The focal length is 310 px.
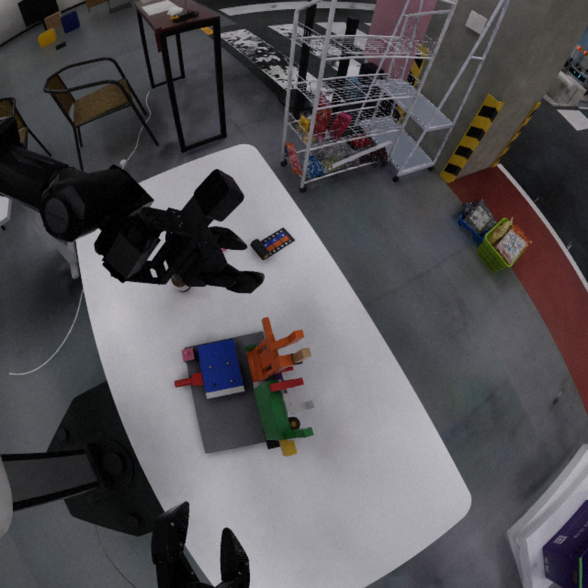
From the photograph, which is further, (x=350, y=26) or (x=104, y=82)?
(x=350, y=26)

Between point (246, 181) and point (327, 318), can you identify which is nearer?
point (327, 318)

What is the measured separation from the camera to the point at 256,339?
626mm

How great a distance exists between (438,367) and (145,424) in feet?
4.570

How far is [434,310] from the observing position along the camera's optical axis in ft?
5.113

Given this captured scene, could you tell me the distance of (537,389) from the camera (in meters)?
1.414

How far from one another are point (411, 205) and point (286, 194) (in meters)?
1.341

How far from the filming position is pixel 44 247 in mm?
1520

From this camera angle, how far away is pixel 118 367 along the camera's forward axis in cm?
58.5

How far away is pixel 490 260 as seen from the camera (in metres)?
1.650

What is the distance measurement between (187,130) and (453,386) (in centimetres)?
243.3

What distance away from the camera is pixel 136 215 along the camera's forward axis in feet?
0.995

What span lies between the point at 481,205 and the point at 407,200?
20.22 inches

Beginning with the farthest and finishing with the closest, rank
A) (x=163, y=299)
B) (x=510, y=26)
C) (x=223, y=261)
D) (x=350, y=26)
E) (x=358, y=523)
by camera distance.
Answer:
(x=350, y=26) → (x=510, y=26) → (x=163, y=299) → (x=358, y=523) → (x=223, y=261)

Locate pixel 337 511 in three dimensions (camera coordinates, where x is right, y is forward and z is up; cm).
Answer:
(8.9, 50.9, -44.4)

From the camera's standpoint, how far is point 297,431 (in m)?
0.413

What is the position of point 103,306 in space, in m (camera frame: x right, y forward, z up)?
(-0.458, 0.634, -0.030)
